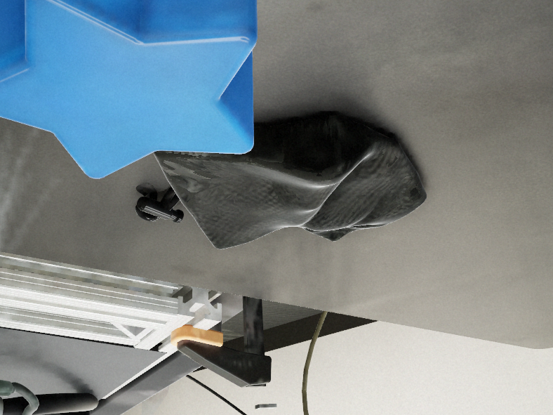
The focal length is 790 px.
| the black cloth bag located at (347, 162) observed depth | 14.1 inches |
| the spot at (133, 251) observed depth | 20.0 inches |
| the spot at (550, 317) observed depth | 24.9 inches |
